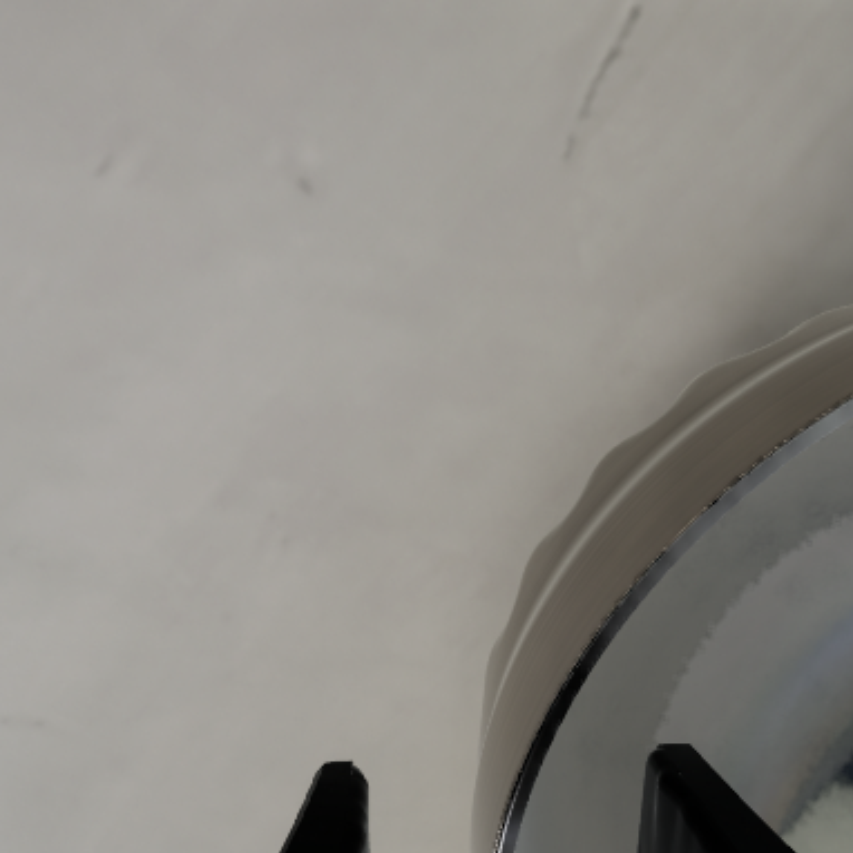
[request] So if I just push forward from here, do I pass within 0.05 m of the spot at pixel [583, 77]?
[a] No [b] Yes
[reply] a
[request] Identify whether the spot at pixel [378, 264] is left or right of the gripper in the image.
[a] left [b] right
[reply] a
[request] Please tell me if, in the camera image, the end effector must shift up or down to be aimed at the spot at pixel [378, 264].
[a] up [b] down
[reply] a
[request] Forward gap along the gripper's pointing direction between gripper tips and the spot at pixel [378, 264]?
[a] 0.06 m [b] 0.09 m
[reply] a
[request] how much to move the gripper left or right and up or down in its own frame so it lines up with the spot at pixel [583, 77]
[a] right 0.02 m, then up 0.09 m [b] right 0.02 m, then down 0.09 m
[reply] a
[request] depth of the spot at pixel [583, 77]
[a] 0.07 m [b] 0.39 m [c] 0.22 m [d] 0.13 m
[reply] d
